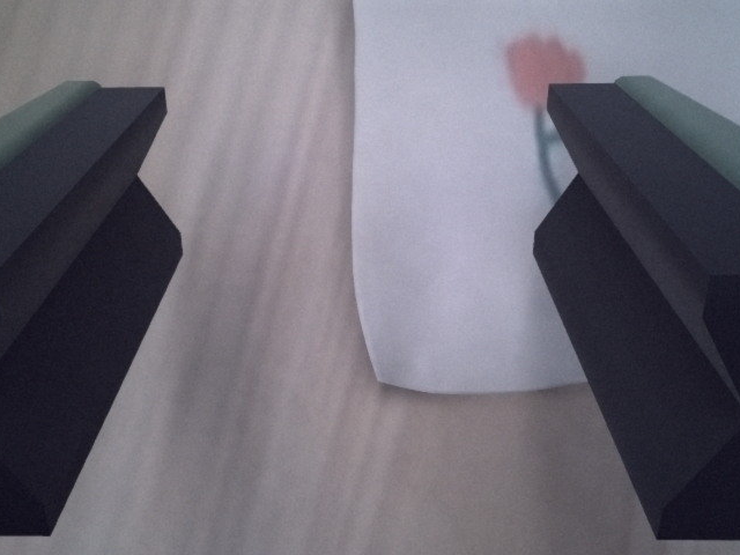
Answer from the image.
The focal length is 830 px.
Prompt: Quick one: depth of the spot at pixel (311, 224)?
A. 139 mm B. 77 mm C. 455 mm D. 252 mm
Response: A.

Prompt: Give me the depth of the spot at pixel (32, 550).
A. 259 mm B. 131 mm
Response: B.

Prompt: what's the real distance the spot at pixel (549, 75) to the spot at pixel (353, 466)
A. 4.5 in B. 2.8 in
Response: B.

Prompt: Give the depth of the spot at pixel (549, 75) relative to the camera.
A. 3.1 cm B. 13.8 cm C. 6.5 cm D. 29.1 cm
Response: B.

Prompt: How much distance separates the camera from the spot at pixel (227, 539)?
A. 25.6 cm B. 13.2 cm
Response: B.

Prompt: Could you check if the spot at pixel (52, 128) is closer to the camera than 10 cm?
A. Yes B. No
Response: A.

